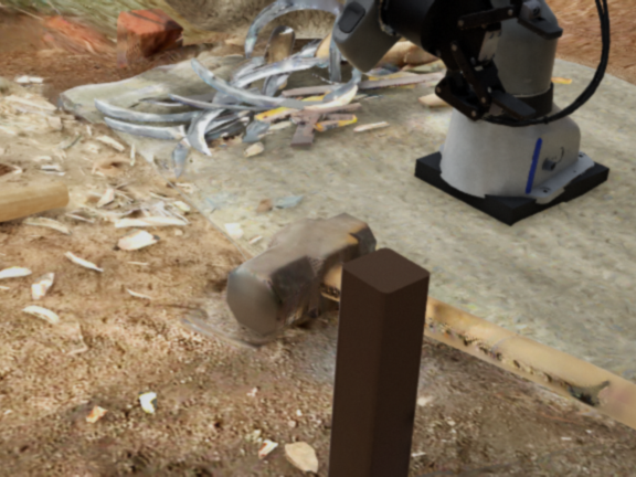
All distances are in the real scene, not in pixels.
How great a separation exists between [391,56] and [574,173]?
0.40m

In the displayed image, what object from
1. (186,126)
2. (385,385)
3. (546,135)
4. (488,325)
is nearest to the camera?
(385,385)

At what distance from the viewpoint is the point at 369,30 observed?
3.928 ft

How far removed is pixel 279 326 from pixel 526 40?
0.49 metres

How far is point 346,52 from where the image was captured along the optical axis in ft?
3.93

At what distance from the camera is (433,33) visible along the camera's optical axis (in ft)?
3.84

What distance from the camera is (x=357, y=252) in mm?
1365

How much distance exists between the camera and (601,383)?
3.888ft

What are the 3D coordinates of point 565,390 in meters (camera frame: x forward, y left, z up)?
(1.202, -0.240, -0.147)

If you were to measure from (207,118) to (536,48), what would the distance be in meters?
0.49

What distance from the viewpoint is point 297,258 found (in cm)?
131.3

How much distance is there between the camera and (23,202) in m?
1.48

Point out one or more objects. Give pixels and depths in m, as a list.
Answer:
- reddish-brown brick (151, 31): 2.003 m
- stake (375, 410): 0.651 m

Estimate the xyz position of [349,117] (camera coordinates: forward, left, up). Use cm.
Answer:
(177.6, -4.5, 17.4)

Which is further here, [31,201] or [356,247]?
[31,201]

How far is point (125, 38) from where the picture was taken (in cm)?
201.5

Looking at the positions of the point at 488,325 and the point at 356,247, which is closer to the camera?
the point at 488,325

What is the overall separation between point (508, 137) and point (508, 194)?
0.251 ft
